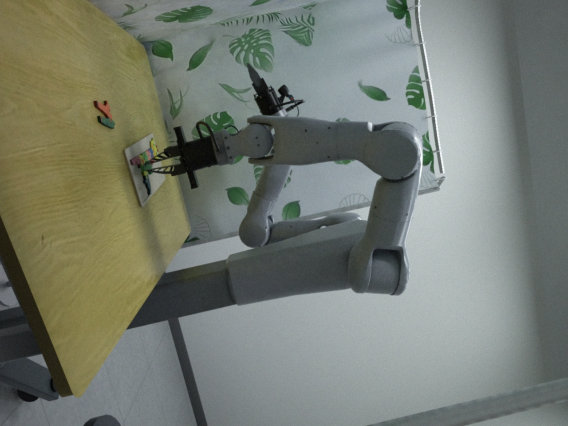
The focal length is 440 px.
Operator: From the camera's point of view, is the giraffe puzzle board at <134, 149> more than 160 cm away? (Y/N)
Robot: N
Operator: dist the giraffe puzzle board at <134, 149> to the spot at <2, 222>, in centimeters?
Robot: 57.7 cm
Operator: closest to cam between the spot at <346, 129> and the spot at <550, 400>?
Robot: the spot at <550, 400>
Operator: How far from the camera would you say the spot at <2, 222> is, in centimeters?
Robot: 47.9 cm
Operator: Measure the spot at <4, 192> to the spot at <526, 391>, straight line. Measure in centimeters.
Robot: 61.1 cm
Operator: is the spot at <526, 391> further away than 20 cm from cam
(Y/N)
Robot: Y
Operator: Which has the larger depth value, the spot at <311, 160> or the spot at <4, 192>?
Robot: the spot at <311, 160>
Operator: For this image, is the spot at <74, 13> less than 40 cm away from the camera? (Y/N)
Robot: N
